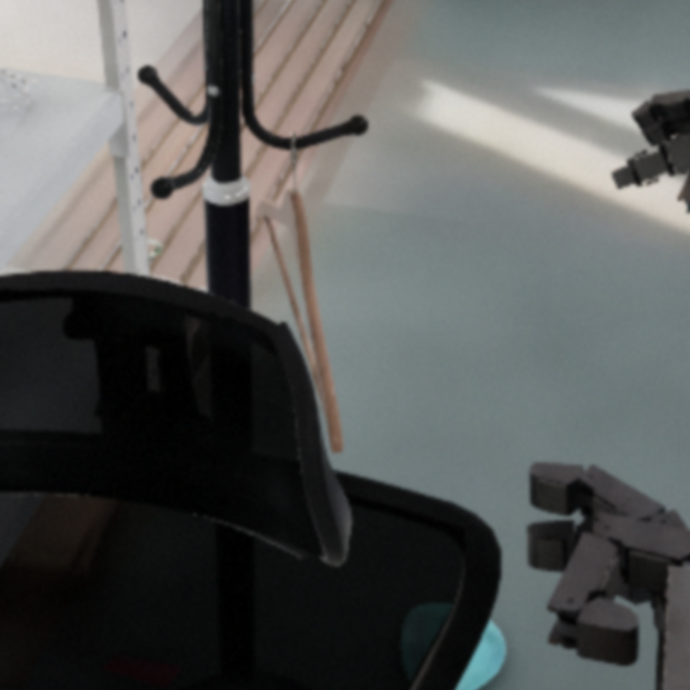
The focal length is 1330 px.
Between the black office chair at pixel column 122, row 519 and the spot at column 325, row 194, the distance is 2.20 metres.
The distance from the camera to the black office chair at pixel column 122, row 519 is 1.07 metres.
For the light brown clothes hanger at pixel column 291, row 211 versus the spot at column 325, row 194, the deeper object is the spot at column 325, row 194.
In the depth comparison of the spot at column 446, row 296 and the spot at column 95, row 102, the closer one is the spot at column 95, row 102.
The camera sees the spot at column 129, row 156 at a depth of 2.12 metres.
Of the spot at column 664, row 272 and the spot at column 642, row 674, the more remote from the camera is the spot at column 664, row 272.
Measured from the camera, the spot at column 453, row 683 is 1.05 metres away.
